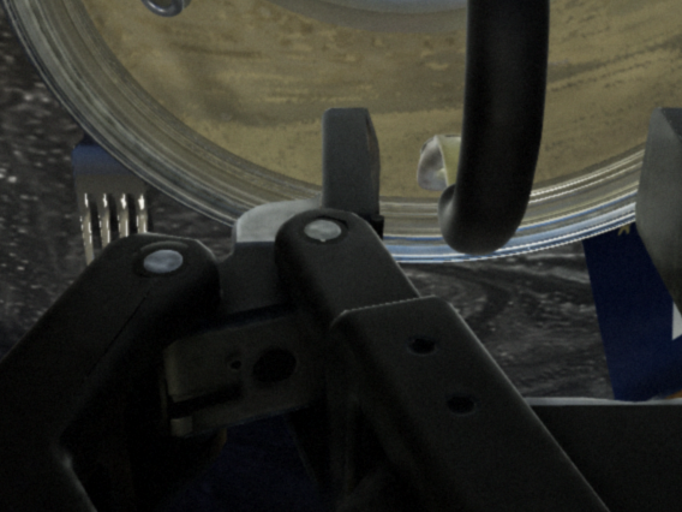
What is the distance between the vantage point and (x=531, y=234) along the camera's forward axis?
0.260 m

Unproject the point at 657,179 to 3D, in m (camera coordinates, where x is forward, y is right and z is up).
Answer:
(0.162, 0.049, 0.012)

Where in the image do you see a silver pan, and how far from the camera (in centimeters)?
[111, 142], 22.9 centimeters

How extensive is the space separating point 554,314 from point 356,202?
0.334 metres

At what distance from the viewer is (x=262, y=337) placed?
4.66 inches

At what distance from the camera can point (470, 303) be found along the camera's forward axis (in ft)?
1.463

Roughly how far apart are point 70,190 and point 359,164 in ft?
0.864

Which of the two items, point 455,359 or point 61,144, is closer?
point 455,359

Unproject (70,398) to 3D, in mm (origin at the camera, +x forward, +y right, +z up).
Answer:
(96, -25, -13)

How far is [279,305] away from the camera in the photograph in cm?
11.9

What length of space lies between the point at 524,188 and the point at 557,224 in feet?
0.324

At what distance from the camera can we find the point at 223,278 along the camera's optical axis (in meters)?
0.123

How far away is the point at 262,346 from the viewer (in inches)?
4.69

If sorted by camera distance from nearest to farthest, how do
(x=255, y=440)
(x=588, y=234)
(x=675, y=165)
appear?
1. (x=675, y=165)
2. (x=588, y=234)
3. (x=255, y=440)

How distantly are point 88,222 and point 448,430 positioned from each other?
1.046 ft

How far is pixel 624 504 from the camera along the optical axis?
0.088 m

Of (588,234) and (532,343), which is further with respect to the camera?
(532,343)

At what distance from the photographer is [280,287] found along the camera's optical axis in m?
0.122
